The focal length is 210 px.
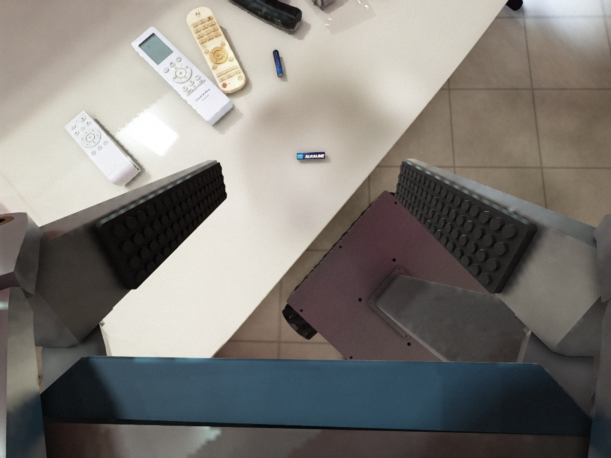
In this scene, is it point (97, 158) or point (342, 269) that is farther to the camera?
point (342, 269)

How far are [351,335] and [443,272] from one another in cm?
39.5

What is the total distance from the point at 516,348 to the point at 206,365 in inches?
15.88

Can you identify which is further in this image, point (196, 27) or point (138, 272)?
point (196, 27)

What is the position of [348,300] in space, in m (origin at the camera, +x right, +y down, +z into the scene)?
(0.151, 0.254, 0.753)

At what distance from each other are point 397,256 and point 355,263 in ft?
0.501

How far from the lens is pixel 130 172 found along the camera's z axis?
0.318 metres

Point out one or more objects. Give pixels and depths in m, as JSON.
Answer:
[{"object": "large white remote", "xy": [191, 77], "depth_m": 0.331}, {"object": "small white remote", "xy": [111, 152], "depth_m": 0.319}, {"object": "cream remote control", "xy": [208, 42], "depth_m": 0.339}, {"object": "black remote cover", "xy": [283, 17], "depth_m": 0.359}]

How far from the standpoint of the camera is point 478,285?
750 millimetres

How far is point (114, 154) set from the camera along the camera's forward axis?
0.318 metres

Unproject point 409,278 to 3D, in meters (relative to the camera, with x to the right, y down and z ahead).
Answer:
(0.322, 0.153, 0.663)

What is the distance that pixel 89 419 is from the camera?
1.7cm

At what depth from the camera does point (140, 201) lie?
6.1 centimetres

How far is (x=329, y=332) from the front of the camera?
74.2 cm

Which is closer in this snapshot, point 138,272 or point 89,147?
point 138,272

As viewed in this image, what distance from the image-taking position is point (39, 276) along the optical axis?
39 mm

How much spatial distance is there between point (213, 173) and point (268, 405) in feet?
0.338

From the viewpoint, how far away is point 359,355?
73.1 cm
